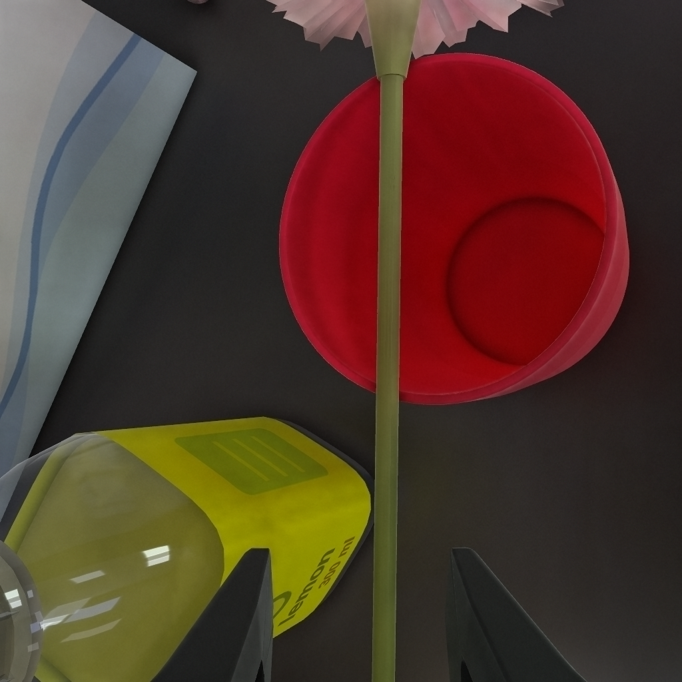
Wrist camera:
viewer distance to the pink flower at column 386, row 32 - 0.162m.
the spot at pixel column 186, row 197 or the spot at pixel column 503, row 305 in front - The spot at pixel column 503, row 305.
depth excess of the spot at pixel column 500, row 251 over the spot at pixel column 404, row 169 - 0.037m.
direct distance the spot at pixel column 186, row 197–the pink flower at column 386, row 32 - 0.157m.
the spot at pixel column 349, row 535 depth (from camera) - 0.239m.
